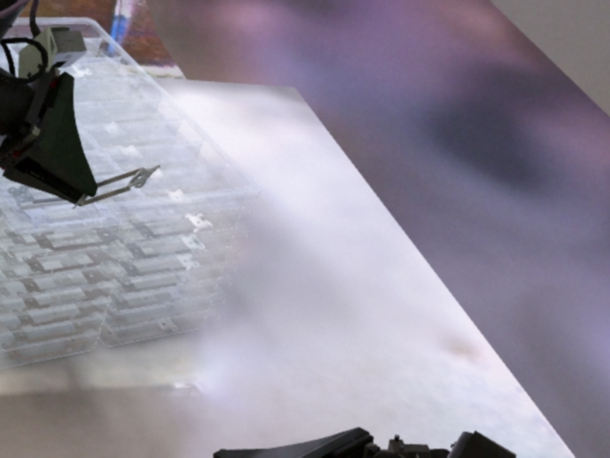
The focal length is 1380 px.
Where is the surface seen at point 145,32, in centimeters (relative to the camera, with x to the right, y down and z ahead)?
(-35.4, -43.7, 308.2)

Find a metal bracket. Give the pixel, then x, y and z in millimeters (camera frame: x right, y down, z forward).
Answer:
[136, 173], at (-162, -53, 1328)

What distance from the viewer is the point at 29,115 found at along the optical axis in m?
1.32

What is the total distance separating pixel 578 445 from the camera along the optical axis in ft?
10.18

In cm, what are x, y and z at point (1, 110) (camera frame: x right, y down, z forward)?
(-29.0, -11.3, 132.0)

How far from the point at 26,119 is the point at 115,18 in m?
1.79

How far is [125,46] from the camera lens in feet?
9.82

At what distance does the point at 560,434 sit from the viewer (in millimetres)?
3117

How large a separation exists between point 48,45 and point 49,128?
0.09 meters

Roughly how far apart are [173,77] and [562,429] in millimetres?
1176

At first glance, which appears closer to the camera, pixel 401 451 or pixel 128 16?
pixel 401 451

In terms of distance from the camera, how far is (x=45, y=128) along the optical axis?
4.344 feet

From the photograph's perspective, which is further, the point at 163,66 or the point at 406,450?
the point at 163,66

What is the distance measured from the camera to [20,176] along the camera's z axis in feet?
4.45

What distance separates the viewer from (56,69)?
1.36 m

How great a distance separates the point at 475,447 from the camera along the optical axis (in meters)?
1.03

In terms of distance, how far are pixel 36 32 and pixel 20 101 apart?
12.1cm

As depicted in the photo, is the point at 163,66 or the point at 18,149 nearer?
the point at 18,149
